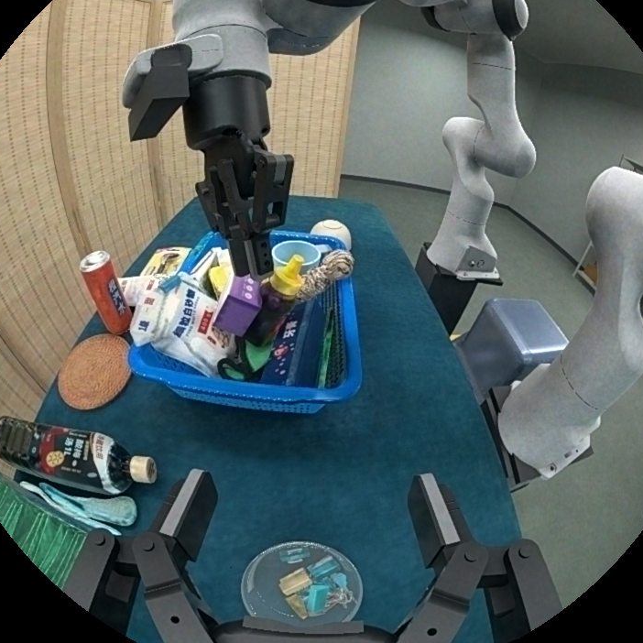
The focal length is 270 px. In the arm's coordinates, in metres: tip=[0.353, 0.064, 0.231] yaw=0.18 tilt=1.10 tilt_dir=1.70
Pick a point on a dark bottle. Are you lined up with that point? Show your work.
Dark bottle: pixel (99, 469)
Where the gripper would land if it went straight down: (300, 518)
Gap right in the picture: about -0.214 m
Gap up in the picture: about -0.006 m, ignoring height (the point only appears above the landing spot because of the viewpoint)
Picture right, in the arm's axes = (cos(yaw), sin(yaw)) = (cos(0.18), sin(0.18)) = (0.984, 0.179)
Picture up, in the arm's axes = (-sin(yaw), cos(yaw)) = (-0.179, 0.984)
Move = gap right * picture right + gap up * picture up = -0.214 * (0.984, 0.179) + (-0.006) * (-0.179, 0.984) = (-0.210, -0.044) m
Goal = tip + move = (0.353, 0.064) + (-0.210, -0.044) = (0.143, 0.020) m
Distance to move = sqrt((-0.210)^2 + (-0.044)^2) = 0.215 m
Lined up (within 0.02 m)? 0.215 >= 0.02, so no
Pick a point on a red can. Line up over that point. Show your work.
Red can: pixel (121, 314)
Where the gripper would land if it went straight down: (300, 518)
Gap right in the picture: about -0.324 m
Gap up in the picture: about 0.243 m
Picture right, in the arm's axes = (cos(yaw), sin(yaw)) = (cos(0.18), sin(0.18)) = (0.984, 0.179)
Picture up, in the arm's axes = (-sin(yaw), cos(yaw)) = (-0.179, 0.984)
Move = gap right * picture right + gap up * picture up = -0.324 * (0.984, 0.179) + 0.243 * (-0.179, 0.984) = (-0.362, 0.181) m
Goal = tip + move = (0.353, 0.064) + (-0.362, 0.181) = (-0.009, 0.245) m
Distance to move = sqrt((-0.362)^2 + 0.181^2) = 0.405 m
Lined up before moving (within 0.02 m)? 0.405 >= 0.02, so no
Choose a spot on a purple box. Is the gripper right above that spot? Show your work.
Purple box: pixel (239, 311)
Where the gripper would land if it went straight down: (300, 518)
Gap right in the picture: about -0.091 m
Gap up in the picture: about 0.219 m
Picture right, in the arm's axes = (cos(yaw), sin(yaw)) = (cos(0.18), sin(0.18)) = (0.984, 0.179)
Picture up, in the arm's axes = (-sin(yaw), cos(yaw)) = (-0.179, 0.984)
Move = gap right * picture right + gap up * picture up = -0.091 * (0.984, 0.179) + 0.219 * (-0.179, 0.984) = (-0.129, 0.199) m
Goal = tip + move = (0.353, 0.064) + (-0.129, 0.199) = (0.224, 0.263) m
Distance to move = sqrt((-0.129)^2 + 0.199^2) = 0.237 m
Lined up (within 0.02 m)? 0.237 >= 0.02, so no
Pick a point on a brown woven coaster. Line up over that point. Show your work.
Brown woven coaster: pixel (102, 376)
Where the gripper would land if it went straight down: (300, 518)
Gap right in the picture: about -0.323 m
Gap up in the picture: about 0.138 m
Picture right, in the arm's axes = (cos(yaw), sin(yaw)) = (cos(0.18), sin(0.18)) = (0.984, 0.179)
Picture up, in the arm's axes = (-sin(yaw), cos(yaw)) = (-0.179, 0.984)
Move = gap right * picture right + gap up * picture up = -0.323 * (0.984, 0.179) + 0.138 * (-0.179, 0.984) = (-0.343, 0.078) m
Goal = tip + move = (0.353, 0.064) + (-0.343, 0.078) = (0.010, 0.142) m
Distance to move = sqrt((-0.343)^2 + 0.078^2) = 0.352 m
Lined up before moving (within 0.02 m)? 0.352 >= 0.02, so no
